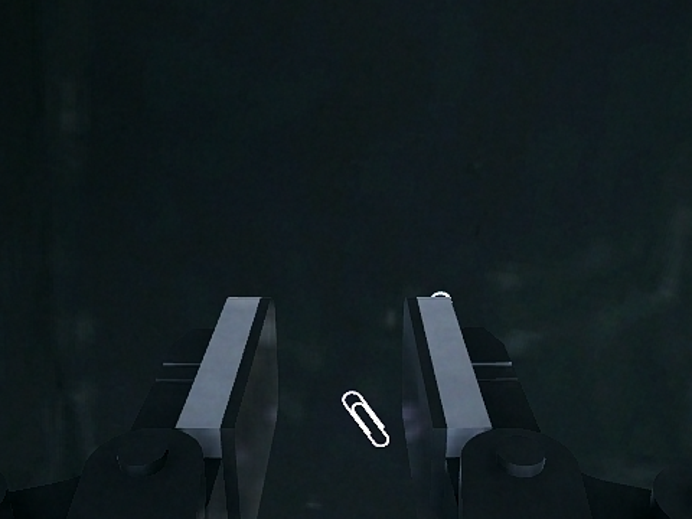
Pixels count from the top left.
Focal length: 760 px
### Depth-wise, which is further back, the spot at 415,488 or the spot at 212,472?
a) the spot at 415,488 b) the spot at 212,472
a

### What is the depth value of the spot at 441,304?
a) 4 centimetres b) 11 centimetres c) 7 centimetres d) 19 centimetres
b

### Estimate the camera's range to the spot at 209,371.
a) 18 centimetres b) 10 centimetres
b

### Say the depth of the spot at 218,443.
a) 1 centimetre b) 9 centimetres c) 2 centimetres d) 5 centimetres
b

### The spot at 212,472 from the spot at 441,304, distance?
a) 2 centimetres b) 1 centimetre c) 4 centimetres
c

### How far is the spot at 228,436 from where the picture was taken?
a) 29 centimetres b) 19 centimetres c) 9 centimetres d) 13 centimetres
c

